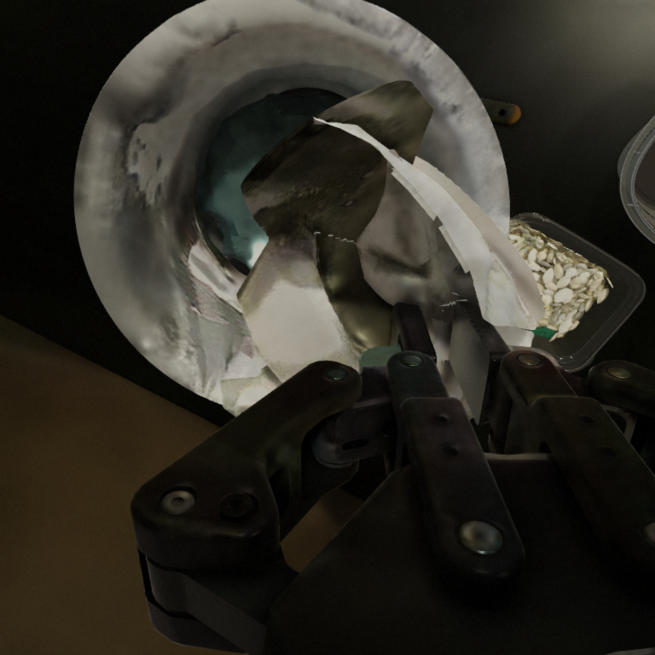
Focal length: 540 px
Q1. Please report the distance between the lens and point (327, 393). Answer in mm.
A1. About 113 millimeters.

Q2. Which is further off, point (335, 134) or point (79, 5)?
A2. Point (79, 5).

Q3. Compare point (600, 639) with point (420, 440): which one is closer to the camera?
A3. Point (600, 639).

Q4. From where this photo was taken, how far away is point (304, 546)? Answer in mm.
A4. About 663 millimeters.

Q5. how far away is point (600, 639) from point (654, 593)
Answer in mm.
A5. About 11 millimeters.

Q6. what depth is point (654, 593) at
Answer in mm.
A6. About 70 millimeters.

